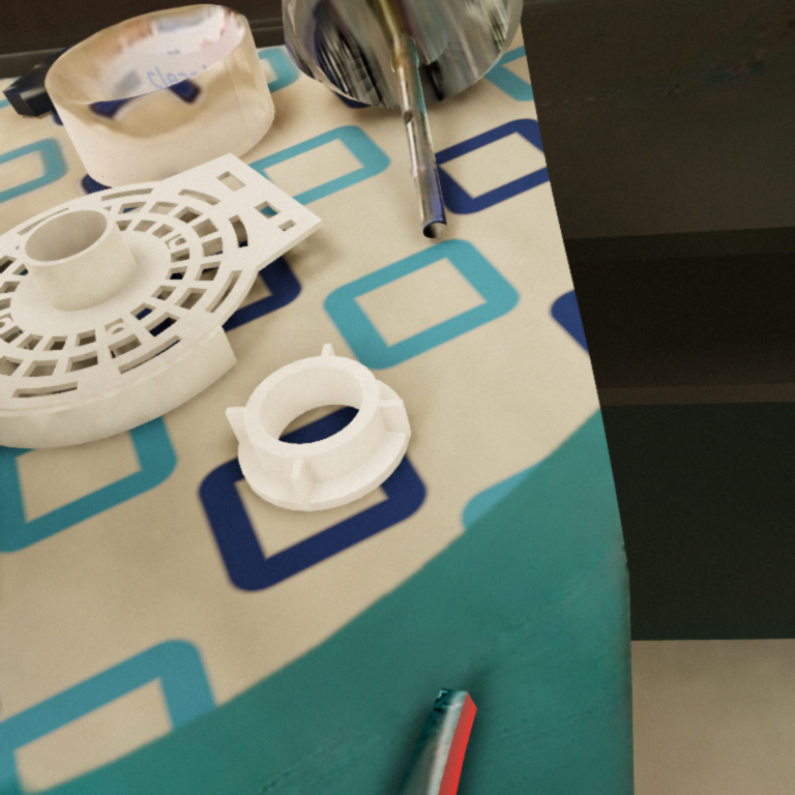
From the image, the width of the white ring nut @ 280,481 is estimated at 44 mm.
In the real scene, the white ring nut @ 280,481 and the tape roll @ 187,108 are separated by 167 mm, point to point.
The distance between the lens and the tape roll @ 187,108 is 317 mm.
In this photo, of the white ring nut @ 280,481 and the red scissors @ 450,711, the one closer to the camera is the red scissors.
